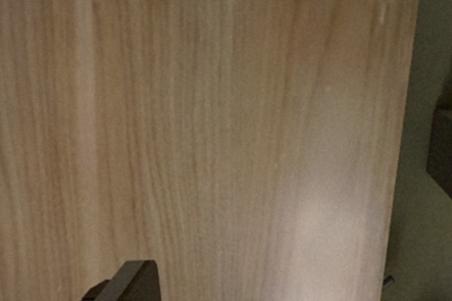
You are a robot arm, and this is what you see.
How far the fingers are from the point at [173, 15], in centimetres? 27.7 cm
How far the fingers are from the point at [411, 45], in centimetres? 26.5 cm
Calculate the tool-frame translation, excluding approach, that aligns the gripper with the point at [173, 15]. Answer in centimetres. left by 9.3 cm, up by 7.6 cm
